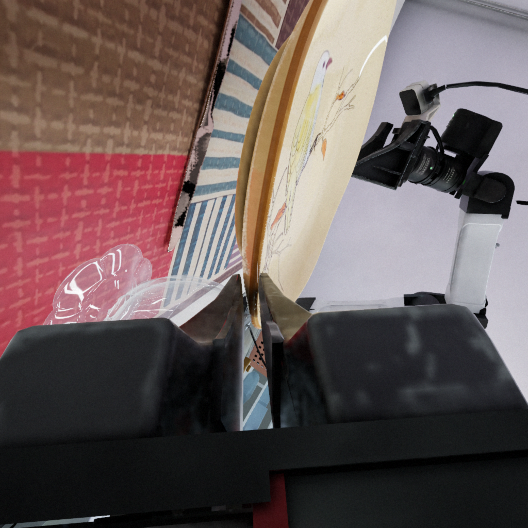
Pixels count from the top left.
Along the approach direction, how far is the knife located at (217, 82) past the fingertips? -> Close to 163 millimeters.
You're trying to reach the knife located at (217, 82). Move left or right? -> That's left.
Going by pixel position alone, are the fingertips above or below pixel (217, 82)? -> The fingertips appear below pixel (217, 82) in the picture.
